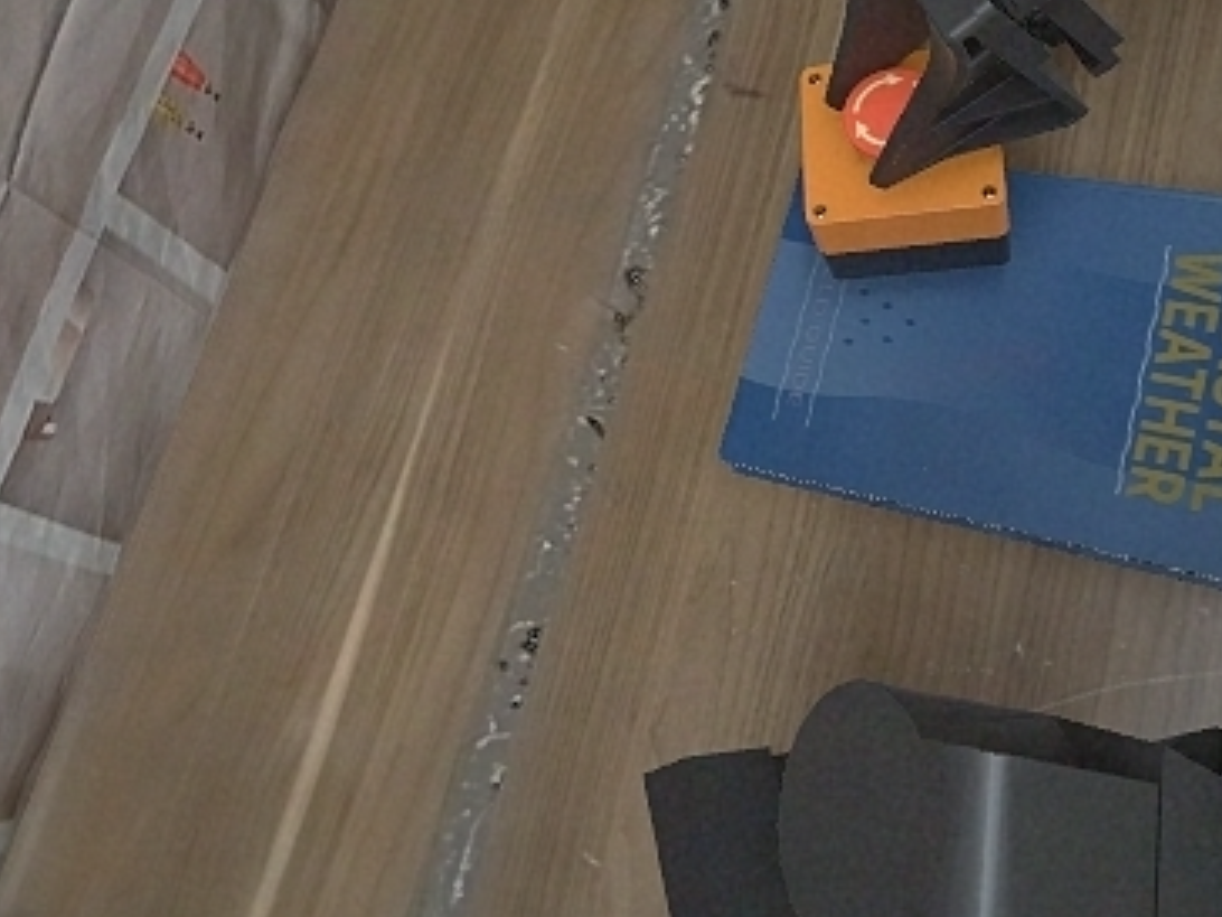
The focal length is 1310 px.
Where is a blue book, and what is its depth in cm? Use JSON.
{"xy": [1200, 458], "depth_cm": 52.8}
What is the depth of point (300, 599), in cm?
71.2
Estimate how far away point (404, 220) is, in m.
0.769
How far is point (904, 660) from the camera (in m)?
0.574
